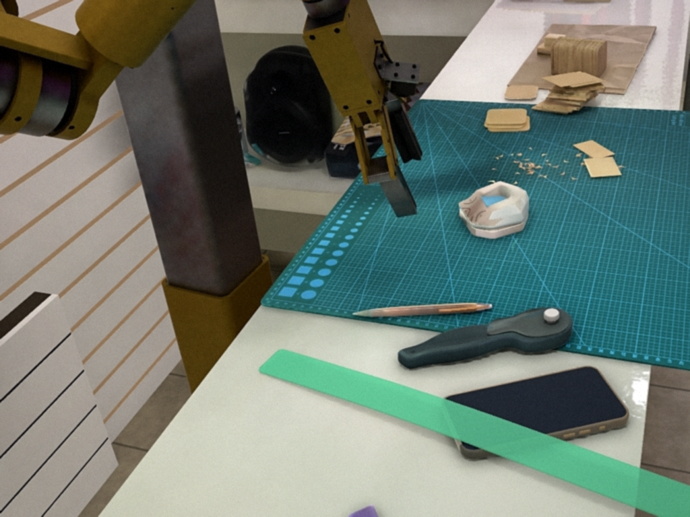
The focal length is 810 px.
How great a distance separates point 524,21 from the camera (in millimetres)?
1662

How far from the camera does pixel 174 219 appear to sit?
1.443 meters

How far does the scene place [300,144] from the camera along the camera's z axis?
2.361 metres

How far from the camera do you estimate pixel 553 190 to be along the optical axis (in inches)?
40.89

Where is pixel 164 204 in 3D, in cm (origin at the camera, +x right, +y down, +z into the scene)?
(-32.1, -9.6, 143.4)

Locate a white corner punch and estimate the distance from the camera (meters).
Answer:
[498, 210], 0.952 meters

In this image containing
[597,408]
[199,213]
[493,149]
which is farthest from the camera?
[199,213]

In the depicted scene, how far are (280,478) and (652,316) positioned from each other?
0.400 meters

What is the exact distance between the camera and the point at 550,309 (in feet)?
2.555

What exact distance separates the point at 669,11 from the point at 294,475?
1.348m

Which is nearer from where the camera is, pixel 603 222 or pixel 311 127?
pixel 603 222

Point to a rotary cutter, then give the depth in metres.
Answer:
(529, 329), 0.773 metres

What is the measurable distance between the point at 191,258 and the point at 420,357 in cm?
79.6

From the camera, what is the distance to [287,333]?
2.772 feet

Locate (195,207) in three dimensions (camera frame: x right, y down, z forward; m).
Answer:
(-0.258, -0.089, 1.400)

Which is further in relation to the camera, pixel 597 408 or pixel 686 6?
pixel 686 6

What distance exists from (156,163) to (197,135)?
10.2 centimetres

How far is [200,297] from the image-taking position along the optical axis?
1.509m

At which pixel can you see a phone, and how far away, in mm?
[585, 406], 695 mm

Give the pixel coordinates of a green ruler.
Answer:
[471,425]

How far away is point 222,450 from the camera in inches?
28.00
